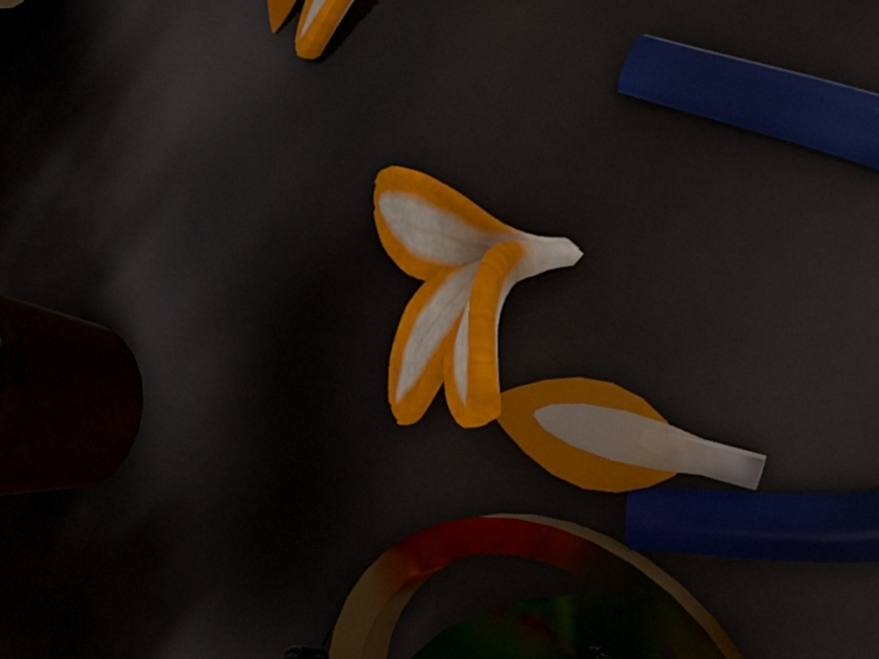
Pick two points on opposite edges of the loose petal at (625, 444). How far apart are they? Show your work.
Actual span: about 1.9 cm
Opposite edges: (604, 490), (646, 401)
Span in the image = sqrt((646 - 604)^2 + (490 - 401)^2) = 98 px
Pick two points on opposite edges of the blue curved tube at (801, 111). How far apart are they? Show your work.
Actual span: about 1.2 cm
Opposite edges: (792, 142), (813, 76)
Span in the image = sqrt((813 - 792)^2 + (142 - 76)^2) = 69 px
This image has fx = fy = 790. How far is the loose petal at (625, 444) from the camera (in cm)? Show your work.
Depth = focal length * actual span / span in the image = 790 * 1.9 / 98 = 15.3 cm
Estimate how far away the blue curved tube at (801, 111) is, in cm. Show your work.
Depth = focal length * actual span / span in the image = 790 * 1.2 / 69 = 13.7 cm
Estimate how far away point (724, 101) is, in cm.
14.7
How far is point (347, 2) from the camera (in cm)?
17.5
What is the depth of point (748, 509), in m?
0.140
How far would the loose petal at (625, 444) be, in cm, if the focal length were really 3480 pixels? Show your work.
Depth = focal length * actual span / span in the image = 3480 * 1.9 / 98 = 67.5 cm
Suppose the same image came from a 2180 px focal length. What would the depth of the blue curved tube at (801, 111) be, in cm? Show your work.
Depth = focal length * actual span / span in the image = 2180 * 1.2 / 69 = 37.9 cm
